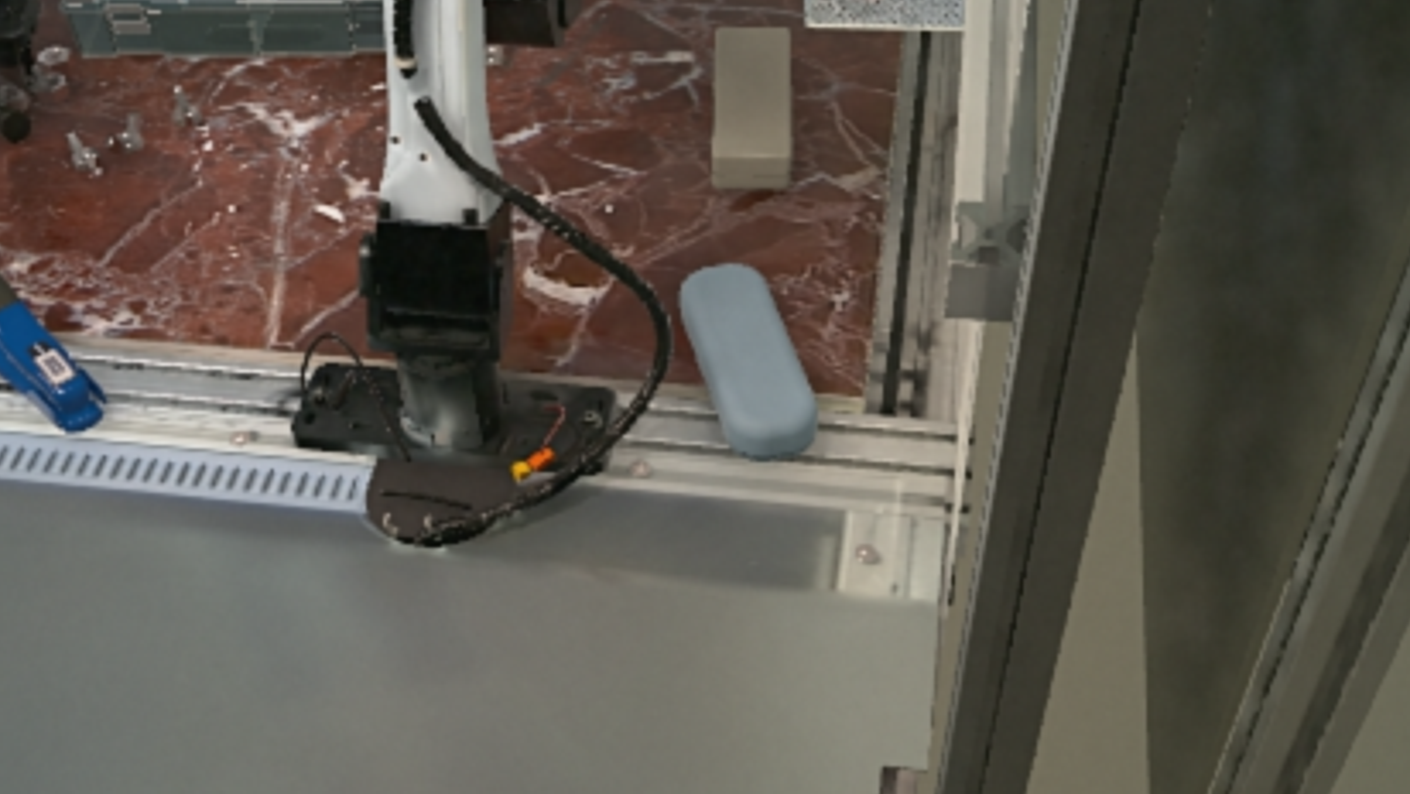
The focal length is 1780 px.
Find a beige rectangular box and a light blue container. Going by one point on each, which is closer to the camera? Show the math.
Beige rectangular box: pixel (761, 152), depth ≈ 127.2 cm
Light blue container: pixel (740, 374), depth ≈ 112.0 cm
Depths: 112.0 < 127.2
Closer to the camera: light blue container
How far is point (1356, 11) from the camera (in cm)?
71.8
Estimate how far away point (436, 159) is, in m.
1.00
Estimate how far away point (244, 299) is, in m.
1.23
